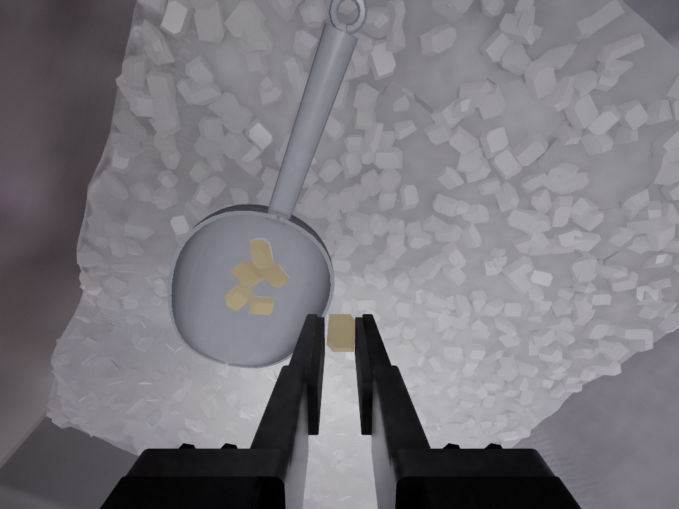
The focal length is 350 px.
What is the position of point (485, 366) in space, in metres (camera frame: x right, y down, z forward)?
(0.098, 0.076, 0.235)

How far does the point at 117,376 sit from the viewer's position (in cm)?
25.0

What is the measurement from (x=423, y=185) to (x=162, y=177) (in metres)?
0.139

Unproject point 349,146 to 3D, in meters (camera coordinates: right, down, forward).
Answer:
(0.005, -0.057, 0.183)

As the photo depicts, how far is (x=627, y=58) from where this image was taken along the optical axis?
0.450 feet

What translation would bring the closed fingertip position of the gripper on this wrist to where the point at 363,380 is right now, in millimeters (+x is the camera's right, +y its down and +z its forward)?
(7, 2, -46)

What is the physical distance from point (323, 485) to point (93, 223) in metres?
0.258

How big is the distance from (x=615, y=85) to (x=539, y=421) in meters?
0.222

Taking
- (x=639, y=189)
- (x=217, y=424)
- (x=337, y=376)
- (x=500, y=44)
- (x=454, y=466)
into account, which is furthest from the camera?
(x=217, y=424)

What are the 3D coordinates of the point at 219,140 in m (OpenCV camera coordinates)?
(-0.060, -0.057, 0.175)

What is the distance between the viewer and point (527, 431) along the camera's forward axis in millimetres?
255

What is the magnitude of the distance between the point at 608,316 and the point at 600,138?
0.111 metres

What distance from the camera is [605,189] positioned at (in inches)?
6.70

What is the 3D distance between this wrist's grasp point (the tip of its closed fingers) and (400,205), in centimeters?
8.8

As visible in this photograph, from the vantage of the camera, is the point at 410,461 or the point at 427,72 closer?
the point at 410,461

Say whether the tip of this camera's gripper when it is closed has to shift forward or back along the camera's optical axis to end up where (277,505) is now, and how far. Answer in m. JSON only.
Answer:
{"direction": "back", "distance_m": 0.089}

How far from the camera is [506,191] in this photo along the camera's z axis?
0.577 ft

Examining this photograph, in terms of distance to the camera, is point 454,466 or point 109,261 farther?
point 109,261

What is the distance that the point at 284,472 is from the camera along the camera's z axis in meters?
0.060

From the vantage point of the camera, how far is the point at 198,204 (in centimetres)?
19.6

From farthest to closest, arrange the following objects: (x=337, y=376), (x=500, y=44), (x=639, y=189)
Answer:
(x=337, y=376) > (x=639, y=189) > (x=500, y=44)

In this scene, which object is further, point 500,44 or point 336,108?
point 336,108

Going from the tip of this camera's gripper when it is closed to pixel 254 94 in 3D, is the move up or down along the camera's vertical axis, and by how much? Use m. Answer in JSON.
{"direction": "up", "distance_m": 0.112}

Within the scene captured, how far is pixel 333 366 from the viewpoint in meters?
0.254

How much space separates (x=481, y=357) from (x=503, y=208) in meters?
0.102

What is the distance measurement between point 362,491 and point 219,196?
254mm

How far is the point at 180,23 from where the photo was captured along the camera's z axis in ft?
0.488
